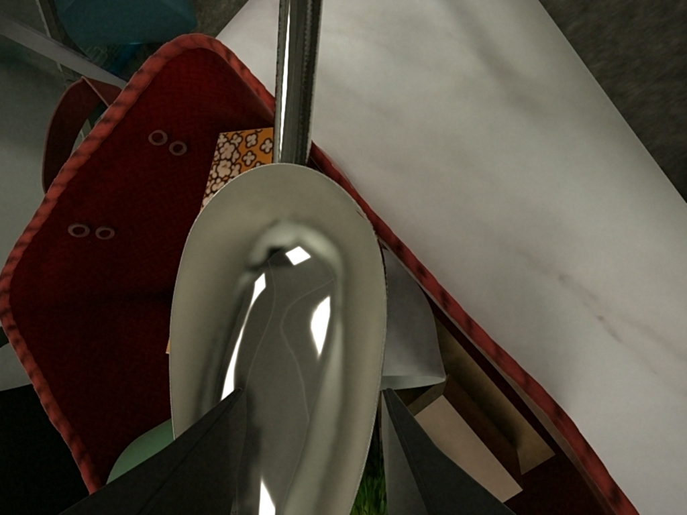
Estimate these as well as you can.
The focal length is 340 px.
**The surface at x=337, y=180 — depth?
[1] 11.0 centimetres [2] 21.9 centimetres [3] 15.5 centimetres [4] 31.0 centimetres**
3

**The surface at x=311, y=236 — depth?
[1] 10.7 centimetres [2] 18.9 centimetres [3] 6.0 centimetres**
2

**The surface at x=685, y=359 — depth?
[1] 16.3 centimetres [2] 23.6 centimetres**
2

